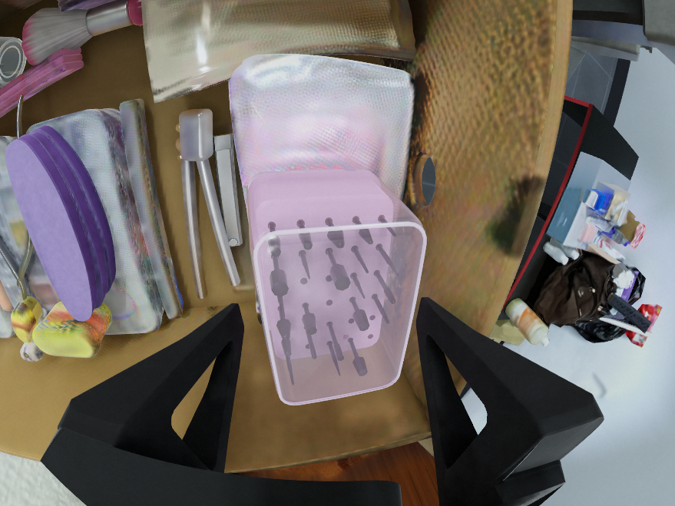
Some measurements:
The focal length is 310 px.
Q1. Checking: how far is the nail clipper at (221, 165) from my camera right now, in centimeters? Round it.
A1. 14

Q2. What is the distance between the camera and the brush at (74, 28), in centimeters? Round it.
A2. 8

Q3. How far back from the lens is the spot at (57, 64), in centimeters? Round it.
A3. 8

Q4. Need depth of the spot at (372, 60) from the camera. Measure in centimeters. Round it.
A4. 15

